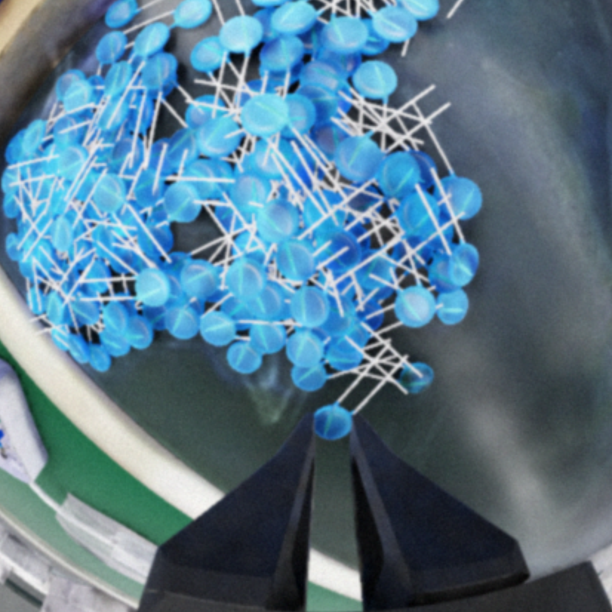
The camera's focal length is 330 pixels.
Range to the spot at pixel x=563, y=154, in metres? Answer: About 0.086 m.
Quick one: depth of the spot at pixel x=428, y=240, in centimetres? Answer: About 9.6 cm.
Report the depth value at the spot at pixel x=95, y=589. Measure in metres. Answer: About 0.319 m.
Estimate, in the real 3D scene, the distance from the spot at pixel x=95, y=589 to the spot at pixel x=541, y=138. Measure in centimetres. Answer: About 71.2 cm.
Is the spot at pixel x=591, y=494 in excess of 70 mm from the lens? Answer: Yes.
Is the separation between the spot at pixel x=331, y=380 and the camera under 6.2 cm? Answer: No.
